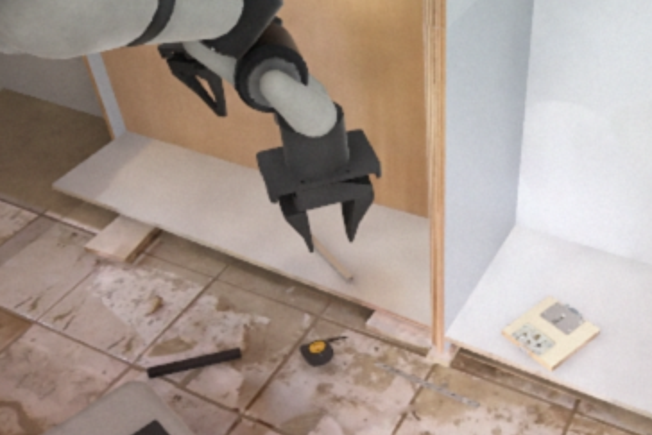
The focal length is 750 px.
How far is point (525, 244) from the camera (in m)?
1.76
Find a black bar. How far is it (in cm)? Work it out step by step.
Pixel: (203, 362)
Edges: (147, 373), (240, 352)
Apparent span = sqrt((240 - 147)**2 + (373 - 352)**2) = 95 px
Real span ~ 20.2 cm
Depth = focal length * real span / apparent span = 750 * 20.2 / 95 = 159.5 cm
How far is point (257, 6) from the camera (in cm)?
53.4
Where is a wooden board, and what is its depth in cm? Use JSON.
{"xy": [550, 332], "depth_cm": 153.9}
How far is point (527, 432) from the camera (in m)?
1.48
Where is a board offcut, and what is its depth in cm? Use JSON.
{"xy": [128, 237], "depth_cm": 194.4}
